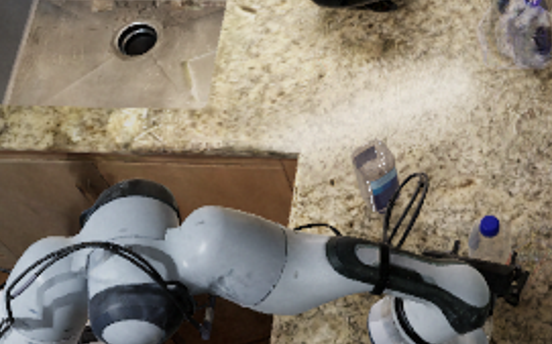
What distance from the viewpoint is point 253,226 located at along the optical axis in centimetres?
119.0

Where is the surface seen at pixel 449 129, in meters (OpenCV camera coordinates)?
(0.314, -0.078, 1.817)

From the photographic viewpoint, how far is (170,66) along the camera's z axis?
2.200m

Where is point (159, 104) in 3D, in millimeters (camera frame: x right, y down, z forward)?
(-244, -141, 2153)

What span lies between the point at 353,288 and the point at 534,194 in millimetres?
619

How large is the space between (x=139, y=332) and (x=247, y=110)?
0.836 metres

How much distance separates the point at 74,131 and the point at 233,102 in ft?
1.030

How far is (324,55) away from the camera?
1947 millimetres

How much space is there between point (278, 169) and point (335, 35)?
283mm

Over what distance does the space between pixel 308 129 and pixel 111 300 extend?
2.649 feet

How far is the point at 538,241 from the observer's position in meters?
1.679

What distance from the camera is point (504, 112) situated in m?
1.812

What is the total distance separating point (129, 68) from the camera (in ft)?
7.281

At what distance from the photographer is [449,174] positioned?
177.3 centimetres

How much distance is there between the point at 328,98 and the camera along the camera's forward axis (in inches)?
74.72

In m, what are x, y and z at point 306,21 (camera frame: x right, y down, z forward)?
(0.061, -0.295, 1.995)

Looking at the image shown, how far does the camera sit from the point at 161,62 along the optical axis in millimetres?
2210
